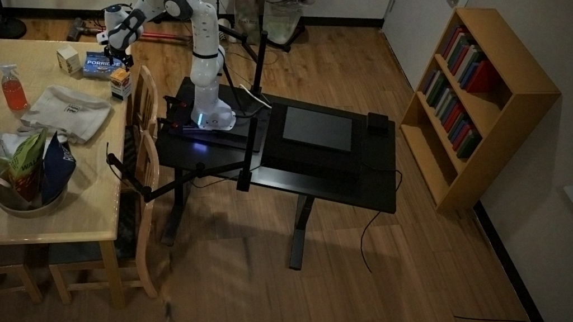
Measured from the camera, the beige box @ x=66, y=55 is 2.6m away.
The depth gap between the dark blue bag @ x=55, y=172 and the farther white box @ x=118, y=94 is 0.6m.
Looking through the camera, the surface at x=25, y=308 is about 2.6m away.
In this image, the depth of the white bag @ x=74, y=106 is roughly 2.4m.
